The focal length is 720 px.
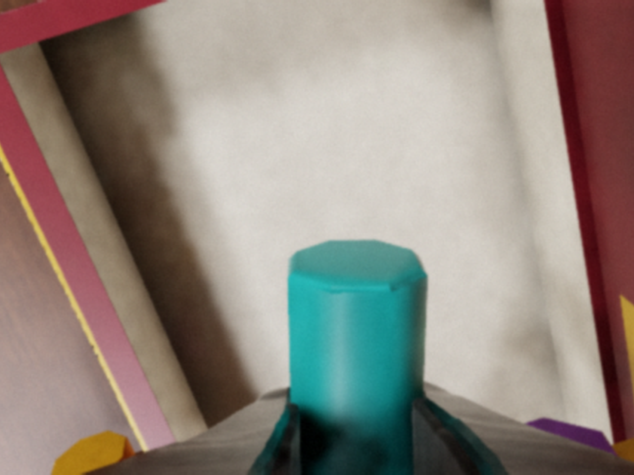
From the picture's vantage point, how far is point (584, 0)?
10.1cm

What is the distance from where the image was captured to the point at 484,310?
0.16m

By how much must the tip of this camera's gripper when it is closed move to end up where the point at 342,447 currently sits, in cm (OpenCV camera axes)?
(-0.2, -0.3, -1.5)

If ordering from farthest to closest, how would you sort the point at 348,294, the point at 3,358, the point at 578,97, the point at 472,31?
the point at 3,358 → the point at 472,31 → the point at 578,97 → the point at 348,294

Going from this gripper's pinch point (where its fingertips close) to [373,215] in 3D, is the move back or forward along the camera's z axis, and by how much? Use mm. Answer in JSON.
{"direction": "forward", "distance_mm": 51}

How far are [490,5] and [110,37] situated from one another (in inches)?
2.70

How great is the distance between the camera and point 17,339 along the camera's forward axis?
0.521 feet

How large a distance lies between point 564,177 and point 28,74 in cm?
9.0

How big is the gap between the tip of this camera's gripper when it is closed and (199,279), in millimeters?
61

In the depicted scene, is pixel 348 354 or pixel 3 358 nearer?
pixel 348 354

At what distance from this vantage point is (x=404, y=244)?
0.15 m

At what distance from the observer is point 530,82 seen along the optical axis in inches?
4.90

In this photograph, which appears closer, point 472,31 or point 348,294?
point 348,294

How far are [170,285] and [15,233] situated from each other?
0.04 m

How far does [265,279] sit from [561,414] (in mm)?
80

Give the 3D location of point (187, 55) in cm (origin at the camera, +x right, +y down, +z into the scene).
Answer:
(-2.3, -3.2, 12.8)

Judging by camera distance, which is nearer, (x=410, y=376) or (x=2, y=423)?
(x=410, y=376)

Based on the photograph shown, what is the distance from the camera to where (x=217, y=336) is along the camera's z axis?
149mm

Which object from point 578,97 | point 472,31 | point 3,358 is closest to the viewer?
point 578,97

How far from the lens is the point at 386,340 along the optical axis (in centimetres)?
7.4

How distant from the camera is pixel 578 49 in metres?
0.11

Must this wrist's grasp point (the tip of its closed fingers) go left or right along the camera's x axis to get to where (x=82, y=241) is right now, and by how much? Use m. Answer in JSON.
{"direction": "left", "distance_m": 0.041}

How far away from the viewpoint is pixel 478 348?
0.16 m

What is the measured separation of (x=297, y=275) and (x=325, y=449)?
0.02 meters

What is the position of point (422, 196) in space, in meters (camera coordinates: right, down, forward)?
(0.021, -0.008, 0.144)

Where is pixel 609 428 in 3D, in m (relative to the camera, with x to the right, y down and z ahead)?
(0.058, 0.038, 0.142)
